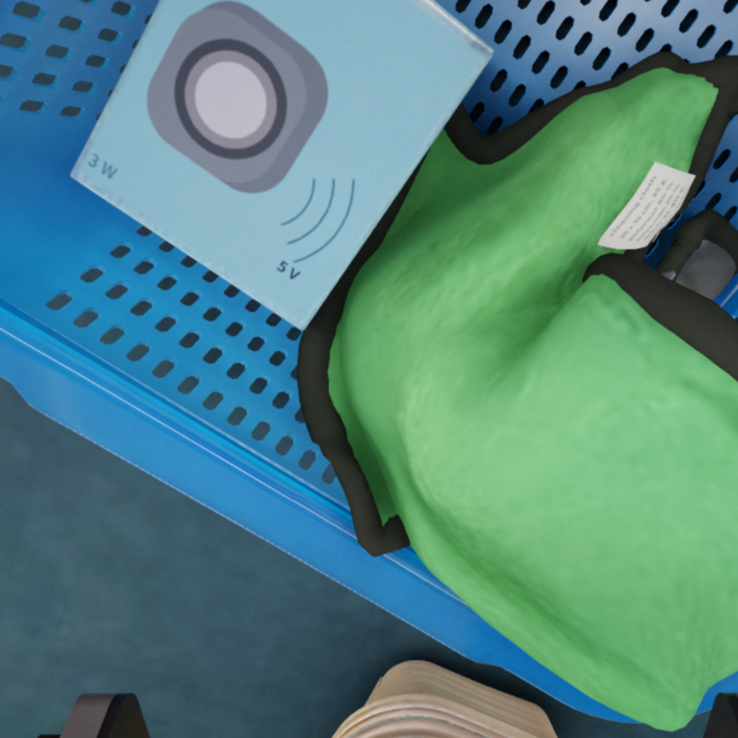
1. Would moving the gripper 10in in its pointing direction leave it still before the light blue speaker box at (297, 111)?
No.
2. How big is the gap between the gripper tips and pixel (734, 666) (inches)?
4.9in.
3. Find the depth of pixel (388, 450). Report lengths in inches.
8.6in.
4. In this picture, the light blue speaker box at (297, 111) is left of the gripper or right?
Left.
